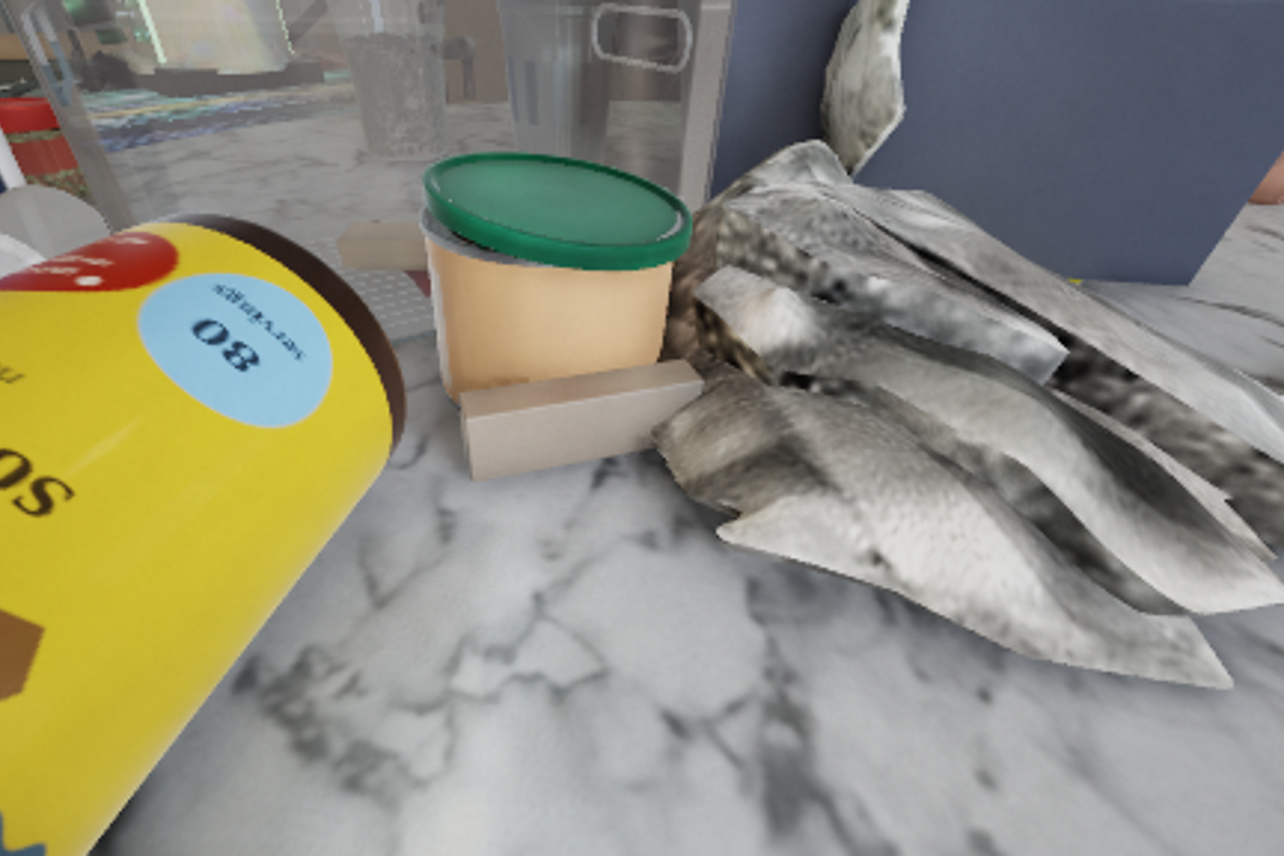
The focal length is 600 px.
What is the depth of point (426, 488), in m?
0.182
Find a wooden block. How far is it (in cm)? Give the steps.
Pixel: (530, 441)
Edges: (464, 438), (692, 400)
Span in pixels = sqrt((692 - 464)**2 + (438 - 400)**2) = 231 px
Physical span ~ 7.2 cm
Distance = focal length * physical span / span in pixels = 600 * 7.2 / 231 = 18.7 cm
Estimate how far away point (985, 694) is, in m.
0.135
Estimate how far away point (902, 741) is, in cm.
12.5
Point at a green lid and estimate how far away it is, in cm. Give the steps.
Pixel: (477, 185)
Edges: (422, 188), (692, 233)
Span in pixels = sqrt((692 - 422)**2 + (233 - 188)**2) = 274 px
Physical span ~ 8.0 cm
Distance = focal length * physical span / span in pixels = 600 * 8.0 / 274 = 17.5 cm
